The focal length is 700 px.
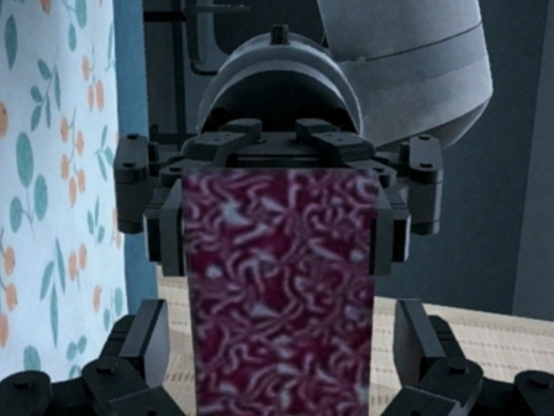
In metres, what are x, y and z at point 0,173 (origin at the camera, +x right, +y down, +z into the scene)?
(-0.169, -0.021, 0.427)

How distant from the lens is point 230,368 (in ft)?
0.725

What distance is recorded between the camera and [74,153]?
0.579 meters

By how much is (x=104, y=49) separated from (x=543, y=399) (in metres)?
0.598

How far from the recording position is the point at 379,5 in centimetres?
40.1

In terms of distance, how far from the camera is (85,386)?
0.543ft

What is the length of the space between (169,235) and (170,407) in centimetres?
6.9

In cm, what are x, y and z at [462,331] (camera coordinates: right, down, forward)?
(31.2, 20.8, 117.3)

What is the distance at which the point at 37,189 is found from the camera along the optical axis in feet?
1.613

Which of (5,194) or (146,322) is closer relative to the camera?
(146,322)

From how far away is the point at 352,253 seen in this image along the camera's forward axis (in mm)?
209

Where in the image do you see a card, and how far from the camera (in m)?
[302,274], 0.211 m

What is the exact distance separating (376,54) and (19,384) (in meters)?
0.307

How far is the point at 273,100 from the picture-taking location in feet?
1.036

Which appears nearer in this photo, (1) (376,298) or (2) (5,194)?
(2) (5,194)

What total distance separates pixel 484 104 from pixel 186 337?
790 mm

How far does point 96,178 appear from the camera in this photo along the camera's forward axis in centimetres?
64.7
